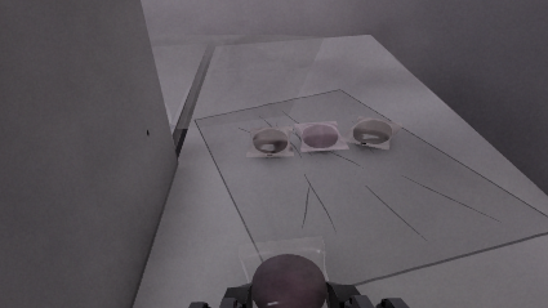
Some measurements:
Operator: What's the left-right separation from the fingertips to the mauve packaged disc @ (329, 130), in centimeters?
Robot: 6.2 right
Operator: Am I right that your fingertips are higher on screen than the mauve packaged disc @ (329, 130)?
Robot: no
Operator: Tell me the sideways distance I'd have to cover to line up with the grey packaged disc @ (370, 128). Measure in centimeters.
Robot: 11.4 right
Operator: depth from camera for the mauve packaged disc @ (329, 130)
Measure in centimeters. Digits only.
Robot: 46.3
